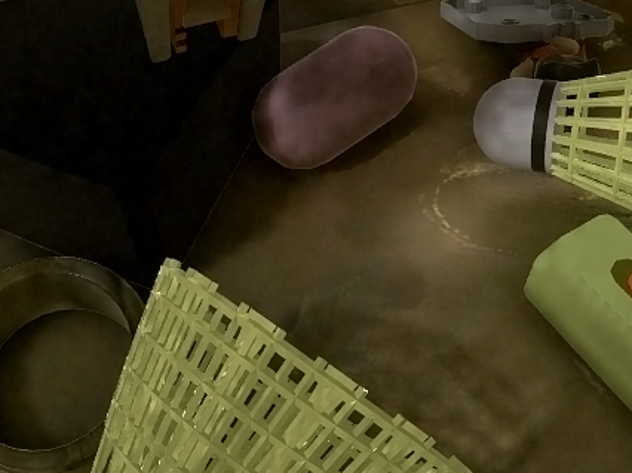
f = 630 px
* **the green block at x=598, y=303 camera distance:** 12 cm
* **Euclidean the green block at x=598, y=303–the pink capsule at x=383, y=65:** 8 cm
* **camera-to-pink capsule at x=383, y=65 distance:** 16 cm
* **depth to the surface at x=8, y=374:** 13 cm
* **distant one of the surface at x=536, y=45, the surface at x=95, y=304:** the surface at x=536, y=45
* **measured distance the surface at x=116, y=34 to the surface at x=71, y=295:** 6 cm
